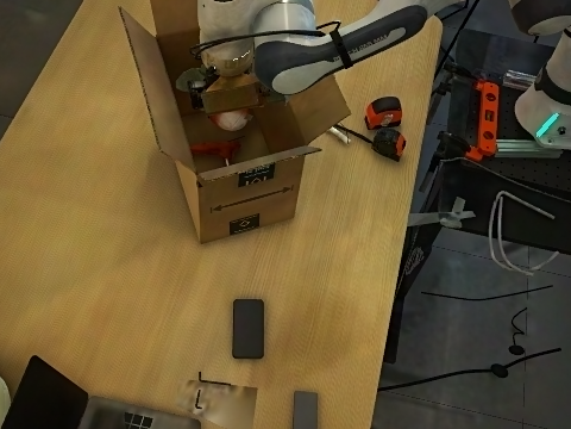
**the depth at the spirit level at 488,100? Tell me briefly.**
The camera is 1.52 meters from the spirit level at 488,100.

**Compared with the phone at 250,325, is the orange measuring tape at 380,111 farther from the camera? Yes or no?**
Yes

**If you measured from the camera, would the surface at 140,266 or the surface at 351,50 be closer? Tell me briefly.**
I'd say the surface at 351,50.

**Would the surface at 8,225 be more than 3 meters from the camera in this shot? Yes or no?**
No

